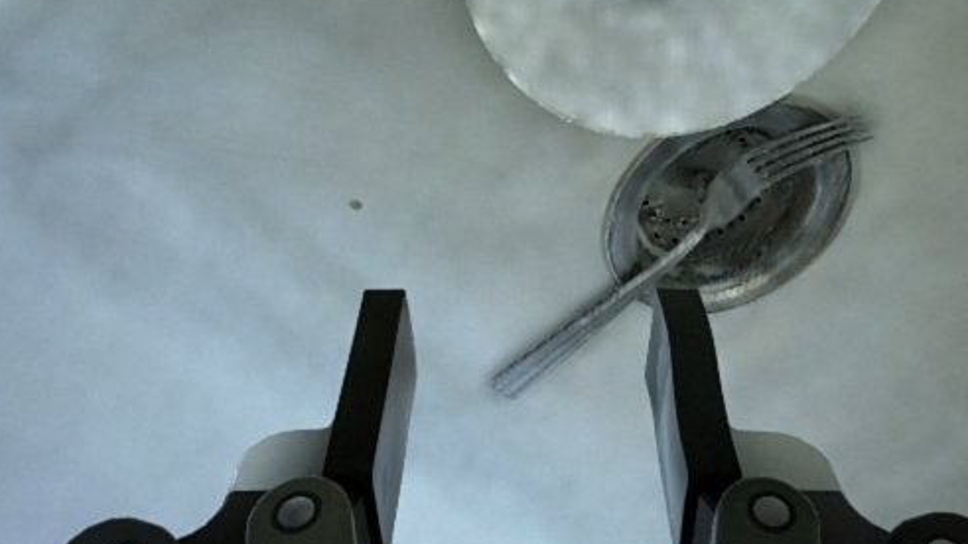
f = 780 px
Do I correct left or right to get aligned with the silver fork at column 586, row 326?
It's right for the silver fork at column 586, row 326.

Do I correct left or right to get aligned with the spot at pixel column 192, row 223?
It's left for the spot at pixel column 192, row 223.

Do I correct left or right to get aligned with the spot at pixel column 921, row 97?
It's right for the spot at pixel column 921, row 97.

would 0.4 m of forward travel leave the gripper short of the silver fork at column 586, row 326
No

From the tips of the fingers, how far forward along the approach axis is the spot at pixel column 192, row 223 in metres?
It's 0.130 m.

